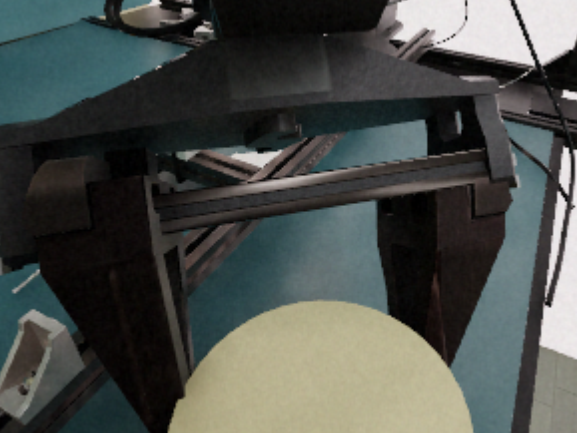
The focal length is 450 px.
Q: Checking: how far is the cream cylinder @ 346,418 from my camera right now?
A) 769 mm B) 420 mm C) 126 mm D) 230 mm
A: C
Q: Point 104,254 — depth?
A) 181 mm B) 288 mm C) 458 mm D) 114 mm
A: D
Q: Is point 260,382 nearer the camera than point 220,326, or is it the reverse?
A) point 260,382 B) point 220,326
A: A
